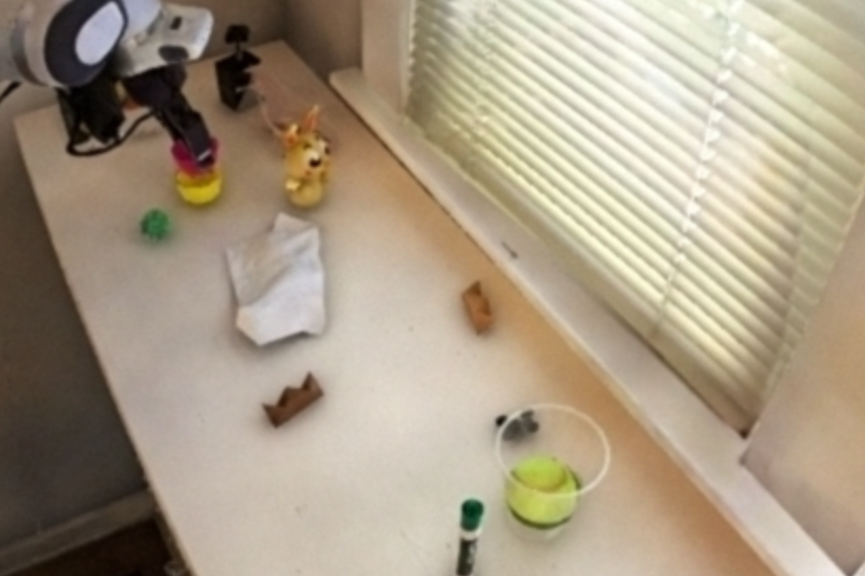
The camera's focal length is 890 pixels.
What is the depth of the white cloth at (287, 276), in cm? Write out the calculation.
Actual size ≈ 10.3 cm
Opposite edges: (234, 284), (322, 272)
Size in the image = √((322 − 234)² + (284 − 272)²) = 89 px
Depth = focal length × actual size ÷ size in the image = 890 × 10.3 ÷ 89 = 103.0 cm
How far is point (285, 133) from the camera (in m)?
1.012
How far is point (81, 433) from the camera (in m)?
1.705
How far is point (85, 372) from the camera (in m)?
1.613
